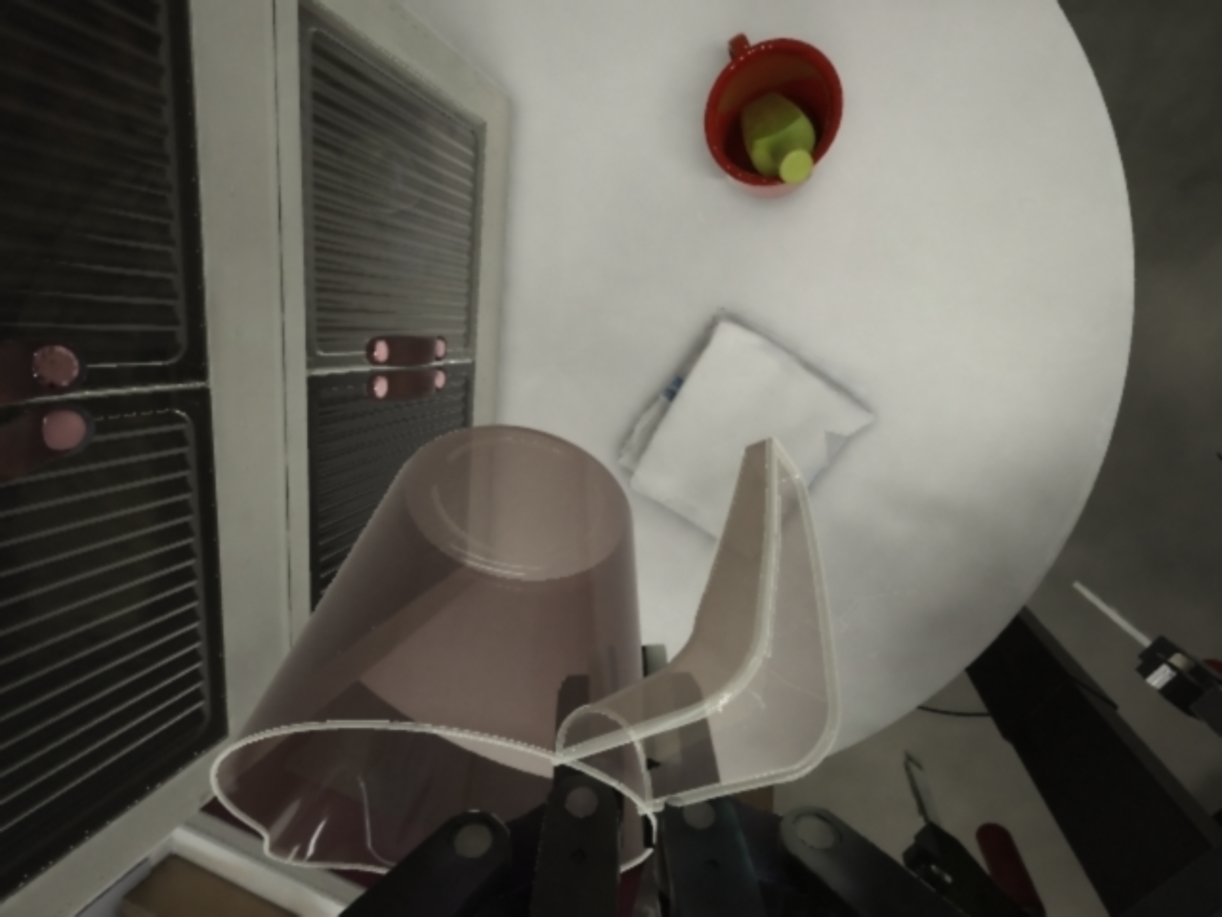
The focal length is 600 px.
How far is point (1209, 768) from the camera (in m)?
1.155
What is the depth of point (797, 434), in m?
0.505
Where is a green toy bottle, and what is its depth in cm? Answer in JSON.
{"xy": [787, 151], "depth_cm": 38.3}
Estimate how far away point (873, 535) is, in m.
0.519
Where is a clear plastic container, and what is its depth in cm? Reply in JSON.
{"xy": [499, 688], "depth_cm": 9.4}
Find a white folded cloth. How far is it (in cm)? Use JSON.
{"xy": [758, 375], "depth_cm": 50.2}
